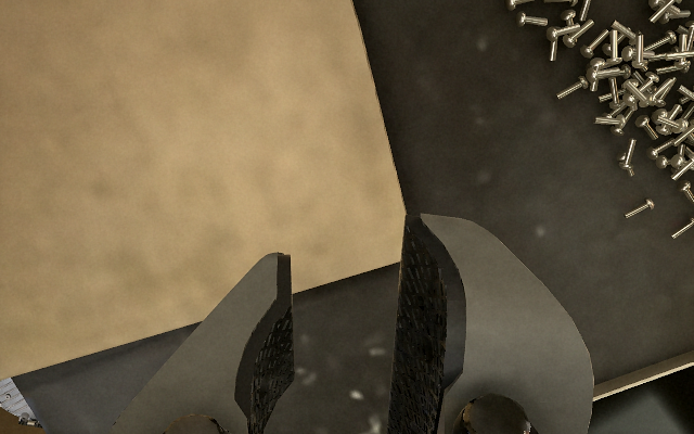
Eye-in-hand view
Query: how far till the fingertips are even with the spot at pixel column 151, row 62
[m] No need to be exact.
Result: 0.08 m
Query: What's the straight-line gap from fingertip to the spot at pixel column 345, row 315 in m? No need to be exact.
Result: 0.12 m
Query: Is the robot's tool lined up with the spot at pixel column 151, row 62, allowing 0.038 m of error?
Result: no
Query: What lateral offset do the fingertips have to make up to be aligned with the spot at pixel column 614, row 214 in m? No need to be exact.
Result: right by 0.10 m
